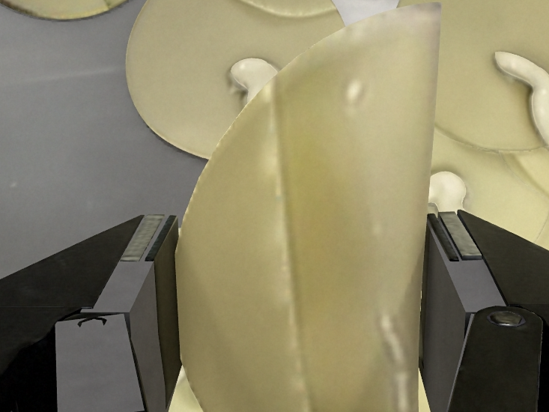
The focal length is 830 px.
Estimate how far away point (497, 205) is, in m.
0.322
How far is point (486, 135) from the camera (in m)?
0.325
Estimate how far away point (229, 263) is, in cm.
13.2
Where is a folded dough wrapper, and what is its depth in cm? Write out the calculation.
Location: (309, 237)
Edges: (190, 199), (427, 213)
Span in pixels = sqrt((427 - 190)^2 + (213 - 199)^2) = 237 px
True span: about 3.7 cm
Depth = focal length * true span / span in pixels = 830 * 3.7 / 237 = 13.0 cm
